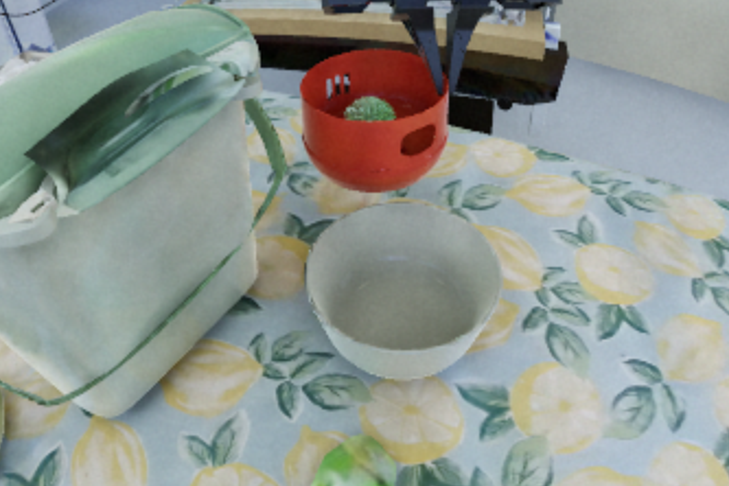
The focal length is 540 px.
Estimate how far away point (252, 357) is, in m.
0.422
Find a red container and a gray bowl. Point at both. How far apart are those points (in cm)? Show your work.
Red container: pixel (373, 145), depth ≈ 37.9 cm
Gray bowl: pixel (360, 279), depth ≈ 45.5 cm
Gap in the image plane ≈ 9.9 cm
Depth gap = 45.5 - 37.9 = 7.6 cm
Straight-line distance = sqrt(gap in the image plane^2 + depth gap^2) = sqrt(9.9^2 + 7.6^2) = 12.5 cm
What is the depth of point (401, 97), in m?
0.471
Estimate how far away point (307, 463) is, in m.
0.358
